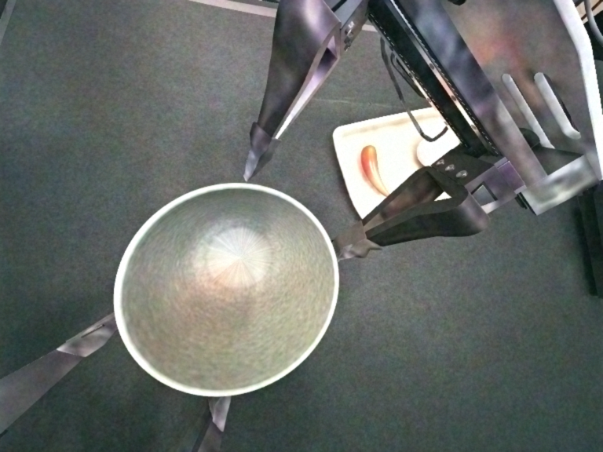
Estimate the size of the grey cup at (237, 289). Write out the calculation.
Real size ~ 10.6 cm
Edge pixels: (114, 289), (338, 289)
Size in the image = 338 - 114 = 224 px
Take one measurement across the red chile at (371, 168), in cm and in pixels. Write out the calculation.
Real size ~ 6.2 cm
Edge pixels: (365, 146), (379, 192)
Size in the image = sqrt((379 - 365)**2 + (192 - 146)**2) = 48 px
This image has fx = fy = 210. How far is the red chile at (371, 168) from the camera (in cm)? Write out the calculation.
Distance from the camera = focal length * real size / size in the image = 210 * 6.2 / 48 = 27.1 cm
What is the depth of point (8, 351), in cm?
20.5
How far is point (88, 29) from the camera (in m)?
0.278
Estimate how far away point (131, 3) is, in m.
0.293
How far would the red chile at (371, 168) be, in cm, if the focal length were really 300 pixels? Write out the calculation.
Distance from the camera = focal length * real size / size in the image = 300 * 6.2 / 48 = 38.8 cm
